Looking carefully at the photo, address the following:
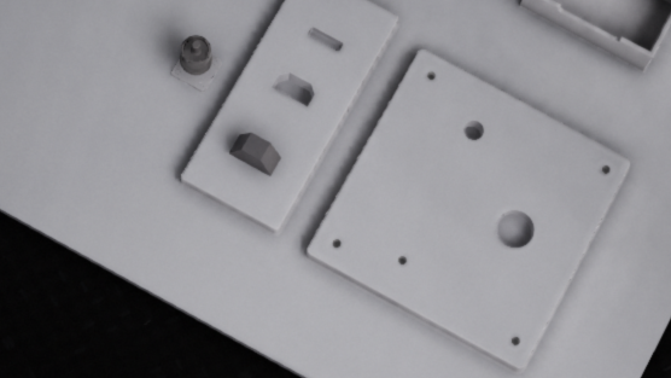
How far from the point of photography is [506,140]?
3.020 feet

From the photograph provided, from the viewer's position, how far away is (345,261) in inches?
35.49

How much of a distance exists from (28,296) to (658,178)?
291 millimetres

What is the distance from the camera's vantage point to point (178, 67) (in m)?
0.926

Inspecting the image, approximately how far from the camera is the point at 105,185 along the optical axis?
2.991 feet

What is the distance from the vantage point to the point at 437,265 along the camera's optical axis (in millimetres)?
904

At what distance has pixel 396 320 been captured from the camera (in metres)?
0.904

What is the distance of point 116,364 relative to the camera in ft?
2.949

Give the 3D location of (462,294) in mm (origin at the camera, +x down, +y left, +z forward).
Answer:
(47, -57, 901)

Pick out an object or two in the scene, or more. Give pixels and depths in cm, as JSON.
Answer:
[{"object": "dark stepped cylinder", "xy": [190, 57], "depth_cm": 90.3}, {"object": "dark grey tapered block", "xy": [245, 145], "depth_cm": 89.5}]

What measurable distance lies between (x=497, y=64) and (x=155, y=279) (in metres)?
0.187

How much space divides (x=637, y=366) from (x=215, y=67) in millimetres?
234

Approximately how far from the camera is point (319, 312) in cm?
90.3

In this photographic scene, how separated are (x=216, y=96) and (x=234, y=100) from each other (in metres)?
0.012

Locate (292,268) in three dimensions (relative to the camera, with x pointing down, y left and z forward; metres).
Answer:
(0.036, 0.019, 0.907)
